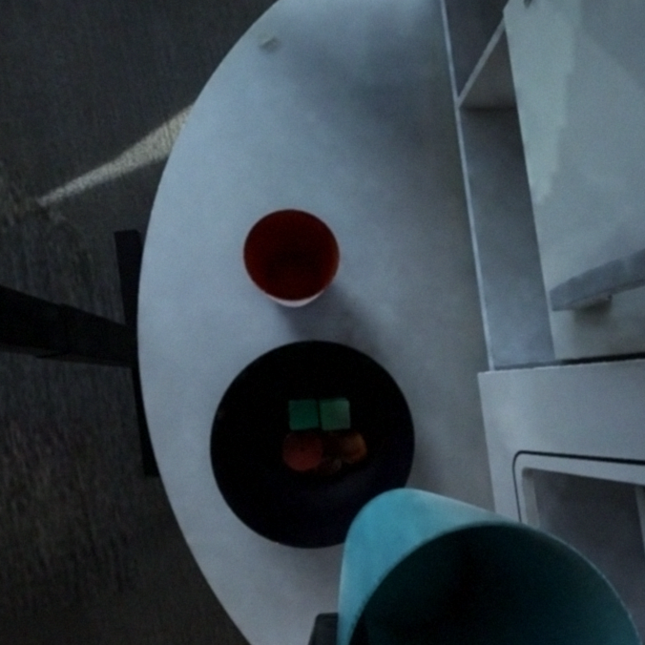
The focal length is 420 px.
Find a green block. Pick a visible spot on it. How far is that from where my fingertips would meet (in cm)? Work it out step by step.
Where the fingertips would meet: at (341, 637), depth: about 11.9 cm
Green block: at (340, 416), depth: about 39.0 cm
Forward = object depth - fingertip depth = 39.0 - 11.9 = 27.1 cm
Right of the fingertips: about -0.7 cm
Down from the fingertips: about -1.4 cm
Straight-line distance = sqrt(forward^2 + right^2 + down^2) = sqrt(27.1^2 + (-0.7)^2 + (-1.4)^2) = 27.1 cm
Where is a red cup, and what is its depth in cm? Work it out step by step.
Pixel: (297, 243)
Edges: (257, 221), (325, 288)
Size in the image = sqrt((325 - 257)^2 + (288 - 221)^2) = 95 px
Physical size: about 8.8 cm
Distance = focal length * physical size / size in the image = 420 * 8.8 / 95 = 38.9 cm
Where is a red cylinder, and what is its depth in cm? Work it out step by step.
Pixel: (311, 442)
Edges: (281, 449), (322, 449)
Size in the image = 322 - 281 = 41 px
Physical size: about 3.8 cm
Distance = focal length * physical size / size in the image = 420 * 3.8 / 41 = 38.9 cm
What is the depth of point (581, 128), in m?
0.224
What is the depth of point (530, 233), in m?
0.383
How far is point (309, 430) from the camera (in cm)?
39.9
